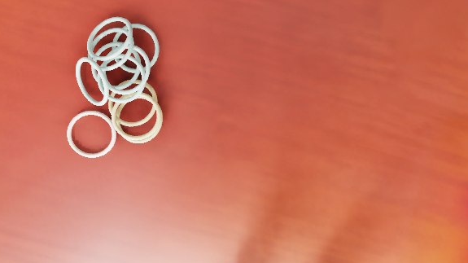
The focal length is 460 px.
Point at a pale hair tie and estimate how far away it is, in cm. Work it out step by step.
Pixel: (98, 113)
Edges: (74, 117), (108, 151)
Size in the image = sqrt((108 - 74)^2 + (151 - 117)^2) = 48 px
Real size ≈ 2.0 cm
Depth = focal length * real size / size in the image = 460 * 2.0 / 48 = 19.2 cm
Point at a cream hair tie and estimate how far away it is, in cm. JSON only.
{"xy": [158, 115], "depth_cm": 18.9}
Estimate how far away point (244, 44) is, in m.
0.196
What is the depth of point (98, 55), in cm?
19.2
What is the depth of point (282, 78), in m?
0.196
